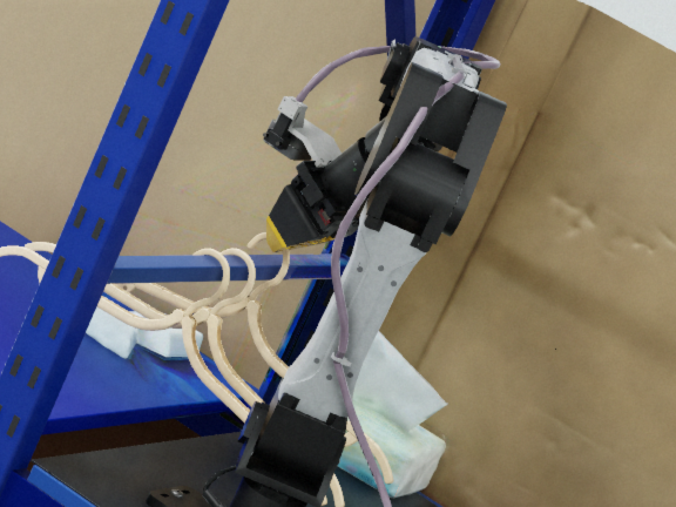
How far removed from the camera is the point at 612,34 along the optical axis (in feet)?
10.077

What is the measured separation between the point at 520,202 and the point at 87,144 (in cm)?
51.1

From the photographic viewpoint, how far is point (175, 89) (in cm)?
264.7

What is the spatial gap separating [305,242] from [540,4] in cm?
36.2

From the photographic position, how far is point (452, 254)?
3.126m

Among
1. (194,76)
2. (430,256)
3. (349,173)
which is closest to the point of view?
(194,76)

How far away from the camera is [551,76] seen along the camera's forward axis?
3.094 metres

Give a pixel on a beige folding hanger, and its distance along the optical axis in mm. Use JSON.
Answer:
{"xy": [263, 346], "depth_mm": 2983}

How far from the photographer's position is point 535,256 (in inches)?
121.71

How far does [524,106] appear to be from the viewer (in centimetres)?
309.8

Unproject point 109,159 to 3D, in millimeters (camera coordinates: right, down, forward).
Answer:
(-200, -83, 2676)

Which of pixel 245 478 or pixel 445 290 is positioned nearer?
pixel 245 478

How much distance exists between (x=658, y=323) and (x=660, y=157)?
0.542ft

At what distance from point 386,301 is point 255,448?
184 mm

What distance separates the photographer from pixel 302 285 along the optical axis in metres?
3.191

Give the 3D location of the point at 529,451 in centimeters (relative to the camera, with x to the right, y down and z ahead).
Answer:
(19.3, 19.9, 307.7)

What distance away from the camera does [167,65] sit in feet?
8.673

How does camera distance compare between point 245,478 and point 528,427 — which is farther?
point 528,427
